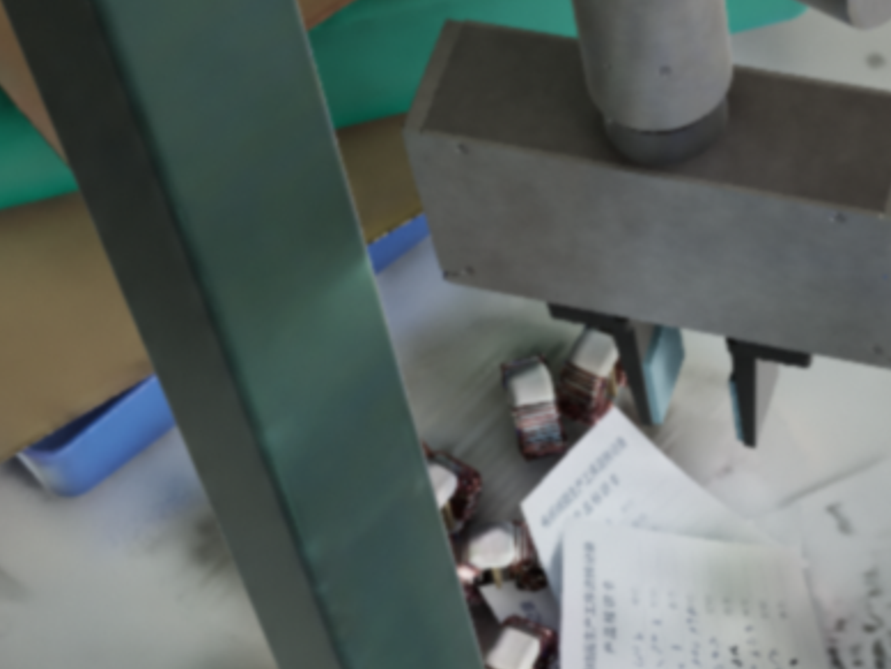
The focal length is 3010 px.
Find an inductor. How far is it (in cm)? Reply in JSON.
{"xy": [538, 417], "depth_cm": 105.2}
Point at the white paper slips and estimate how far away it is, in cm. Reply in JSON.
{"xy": [676, 591], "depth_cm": 102.5}
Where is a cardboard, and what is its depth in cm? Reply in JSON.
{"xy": [21, 348], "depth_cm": 107.9}
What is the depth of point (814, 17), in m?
1.169
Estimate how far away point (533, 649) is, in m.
0.999
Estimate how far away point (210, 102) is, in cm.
55.5
